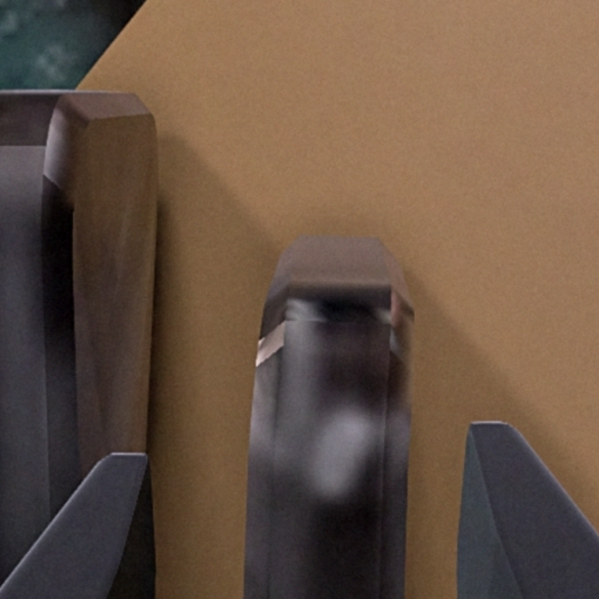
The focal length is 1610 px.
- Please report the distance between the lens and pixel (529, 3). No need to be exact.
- 17 centimetres
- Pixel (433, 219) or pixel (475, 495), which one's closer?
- Pixel (475, 495)
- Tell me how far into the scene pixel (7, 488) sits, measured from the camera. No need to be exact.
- 11 centimetres
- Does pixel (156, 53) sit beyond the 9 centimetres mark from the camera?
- Yes
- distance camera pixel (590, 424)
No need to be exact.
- 18 centimetres
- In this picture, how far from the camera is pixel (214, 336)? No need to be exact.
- 18 centimetres
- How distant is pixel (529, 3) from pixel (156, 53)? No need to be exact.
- 4 centimetres
